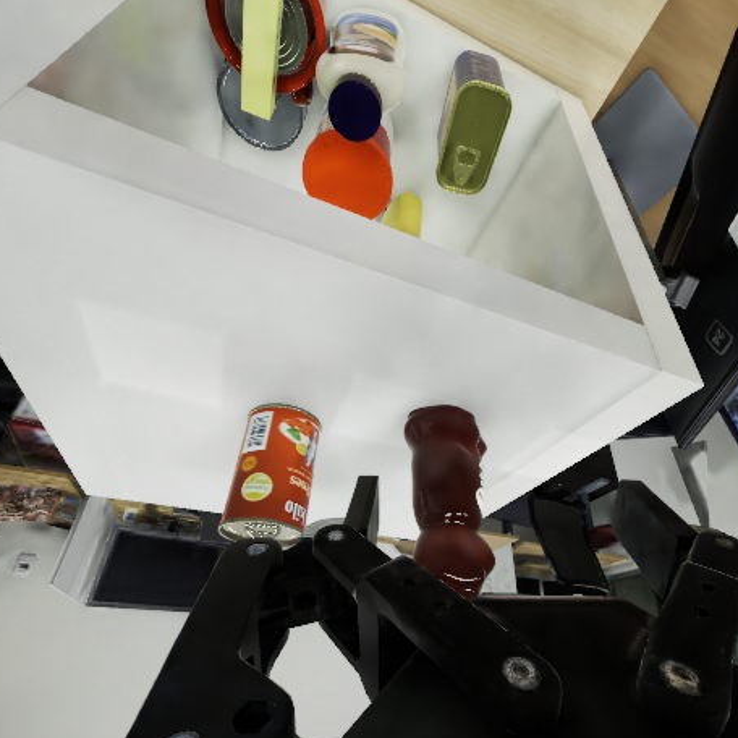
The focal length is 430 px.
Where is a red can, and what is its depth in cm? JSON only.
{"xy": [253, 497], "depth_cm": 25.9}
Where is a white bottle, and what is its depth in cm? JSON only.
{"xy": [364, 49], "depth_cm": 34.3}
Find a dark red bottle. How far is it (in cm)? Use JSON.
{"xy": [455, 455], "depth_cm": 26.9}
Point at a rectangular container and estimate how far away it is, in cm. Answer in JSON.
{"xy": [476, 96], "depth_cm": 39.1}
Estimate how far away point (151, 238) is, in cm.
18.8
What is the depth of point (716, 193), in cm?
58.9
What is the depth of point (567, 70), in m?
0.47
